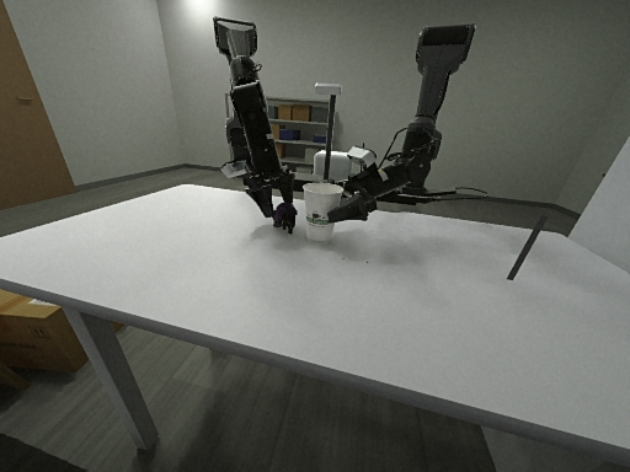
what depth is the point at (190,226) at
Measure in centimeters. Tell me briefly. 54.1 centimetres or so.
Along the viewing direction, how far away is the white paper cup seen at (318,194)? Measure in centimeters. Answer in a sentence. Its depth is about 44.8 centimetres.
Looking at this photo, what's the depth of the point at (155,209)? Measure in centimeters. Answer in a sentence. That's 62.1 centimetres.
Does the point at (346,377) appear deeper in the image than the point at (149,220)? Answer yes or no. no
